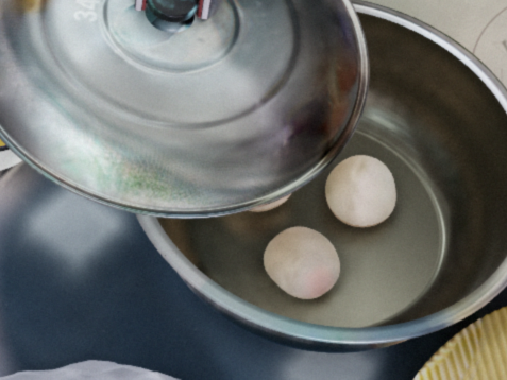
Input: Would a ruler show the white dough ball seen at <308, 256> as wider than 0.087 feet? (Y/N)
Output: Y.
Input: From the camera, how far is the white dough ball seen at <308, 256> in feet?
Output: 5.2 feet.
